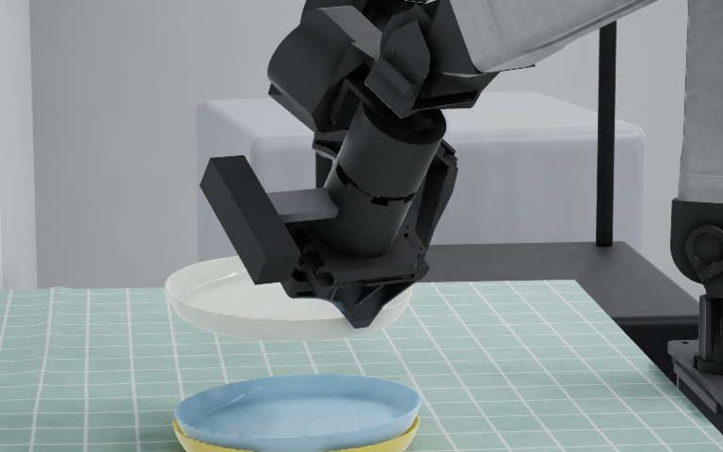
Let me know the depth of pixel [707, 185].
Approximately 5.6 ft.
How far into the scene is pixel [369, 343], counting from the camera?
Approximately 6.3 ft.
Which one's further back, pixel [509, 7] or pixel [123, 308]?
Pixel [123, 308].
closest to cam between pixel [473, 148] and pixel [292, 274]?
Pixel [292, 274].
In this picture, how far from the camera is pixel [413, 99]?
Approximately 4.3 ft.
